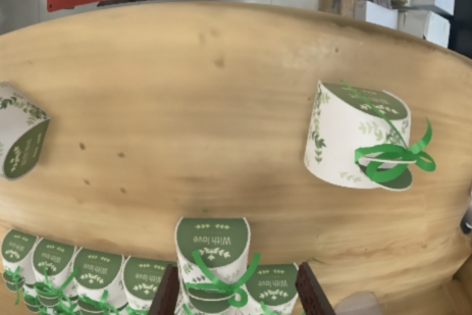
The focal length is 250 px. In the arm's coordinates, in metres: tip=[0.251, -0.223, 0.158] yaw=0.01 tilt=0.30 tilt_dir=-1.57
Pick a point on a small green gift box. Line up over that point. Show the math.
Small green gift box: pixel (6, 127)
Where the gripper would land: (234, 187)
Offset right in the picture: about -0.190 m
Offset up in the picture: about 0.086 m
Picture right, in the arm's axes = (cos(yaw), sin(yaw)) = (cos(0.01), sin(0.01)) = (1.000, 0.010)
Picture up, in the arm's axes = (-sin(yaw), cos(yaw)) = (-0.010, 1.000)
Move = offset right * picture right + offset up * picture up = -0.190 * (1.000, 0.010) + 0.086 * (-0.010, 1.000) = (-0.191, 0.084) m
New position = tip + move = (0.251, -0.223) + (-0.191, 0.084) = (0.060, -0.139) m
Distance to move = sqrt((-0.191)^2 + 0.084^2) = 0.209 m
Lined up before moving (within 0.02 m)? 0.209 >= 0.02, so no
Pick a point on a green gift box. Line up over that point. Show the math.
Green gift box: pixel (207, 257)
Where the gripper would land: (234, 187)
Offset right in the picture: about -0.024 m
Offset up in the picture: about -0.045 m
Picture right, in the arm's axes = (cos(yaw), sin(yaw)) = (cos(0.01), sin(0.01)) = (1.000, 0.010)
Picture up, in the arm's axes = (-sin(yaw), cos(yaw)) = (-0.010, 1.000)
Move = offset right * picture right + offset up * picture up = -0.024 * (1.000, 0.010) + (-0.045) * (-0.010, 1.000) = (-0.024, -0.045) m
New position = tip + move = (0.251, -0.223) + (-0.024, -0.045) = (0.227, -0.268) m
Distance to move = sqrt((-0.024)^2 + (-0.045)^2) = 0.051 m
Lined up before moving (within 0.02 m)? 0.051 >= 0.02, so no
